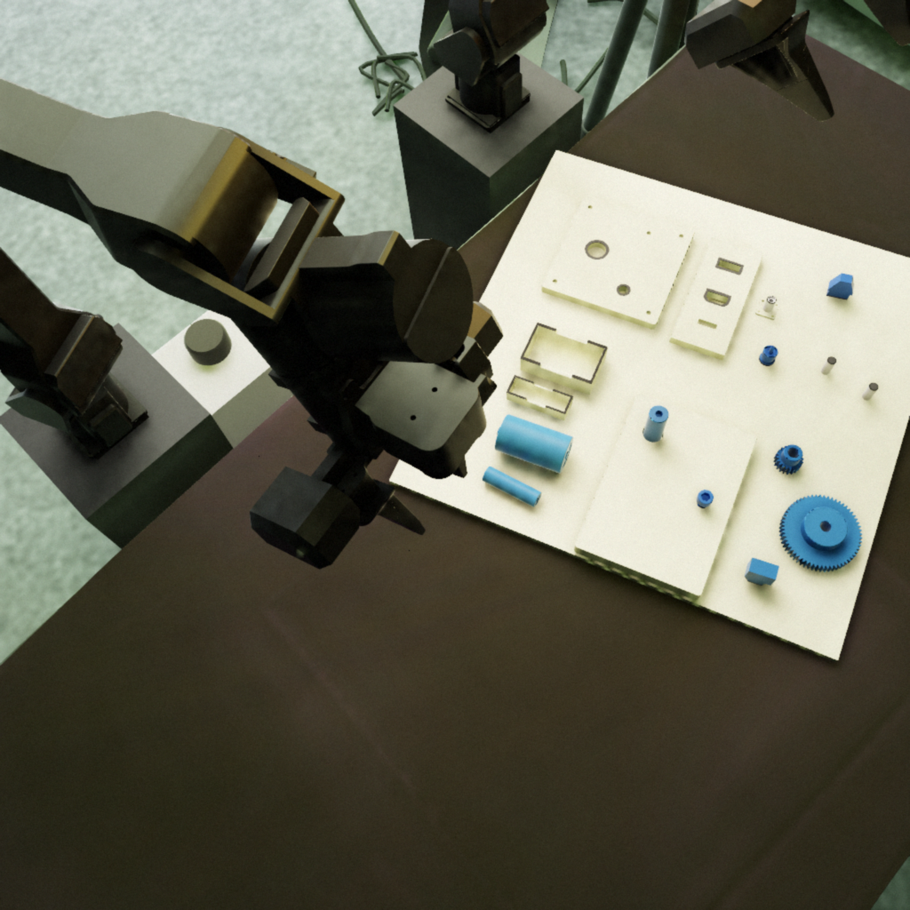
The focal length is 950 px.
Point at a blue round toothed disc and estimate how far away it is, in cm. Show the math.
Pixel: (808, 520)
Opposite edges: (798, 562), (843, 503)
Span in the image = sqrt((843 - 798)^2 + (562 - 503)^2) = 74 px
Physical span: about 6.2 cm
Distance = focal length * physical span / span in the image = 950 * 6.2 / 74 = 79.6 cm
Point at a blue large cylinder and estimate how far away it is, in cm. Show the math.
Pixel: (523, 435)
Opposite edges: (497, 430), (568, 455)
Span in the image = sqrt((568 - 497)^2 + (455 - 430)^2) = 75 px
Physical span: about 6.3 cm
Distance = focal length * physical span / span in the image = 950 * 6.3 / 75 = 79.8 cm
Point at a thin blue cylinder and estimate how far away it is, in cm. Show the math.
Pixel: (531, 493)
Opposite edges: (484, 472), (538, 500)
Span in the image = sqrt((538 - 484)^2 + (500 - 472)^2) = 61 px
Physical span: about 5.1 cm
Distance = focal length * physical span / span in the image = 950 * 5.1 / 61 = 79.4 cm
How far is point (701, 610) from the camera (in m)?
0.756
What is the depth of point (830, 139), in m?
0.937
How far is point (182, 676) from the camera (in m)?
0.758
